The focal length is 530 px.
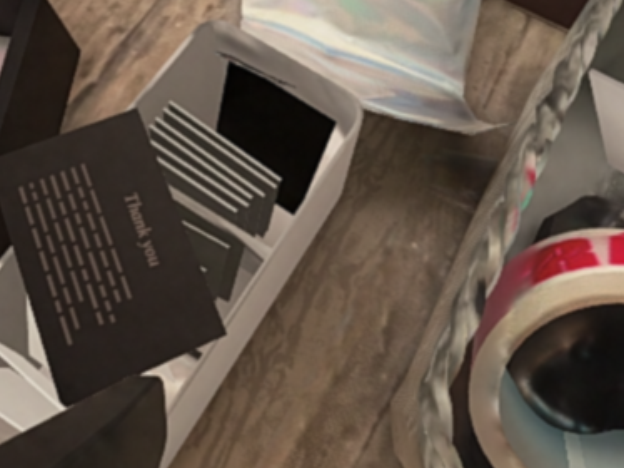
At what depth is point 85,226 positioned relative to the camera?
0.606 ft

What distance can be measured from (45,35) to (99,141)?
0.110m

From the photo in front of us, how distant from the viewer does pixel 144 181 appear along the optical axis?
19.0 centimetres

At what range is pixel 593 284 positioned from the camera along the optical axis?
0.550ft

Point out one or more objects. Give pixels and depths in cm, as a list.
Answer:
- black thank-you card [85,198]: 18.7 cm

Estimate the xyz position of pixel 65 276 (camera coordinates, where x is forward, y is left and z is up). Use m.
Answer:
(0.180, 0.081, -0.013)

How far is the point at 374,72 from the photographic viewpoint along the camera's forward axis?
0.298m

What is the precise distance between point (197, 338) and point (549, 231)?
179mm

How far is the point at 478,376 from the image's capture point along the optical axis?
0.628 feet

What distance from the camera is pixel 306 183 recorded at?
10.17 inches

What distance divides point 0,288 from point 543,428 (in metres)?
0.217

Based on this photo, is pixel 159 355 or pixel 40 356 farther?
pixel 40 356

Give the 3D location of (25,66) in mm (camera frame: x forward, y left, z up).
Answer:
(248, 133, 79)

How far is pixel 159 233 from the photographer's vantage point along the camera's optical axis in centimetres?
18.5

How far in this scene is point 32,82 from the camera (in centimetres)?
25.6

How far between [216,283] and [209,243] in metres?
0.024
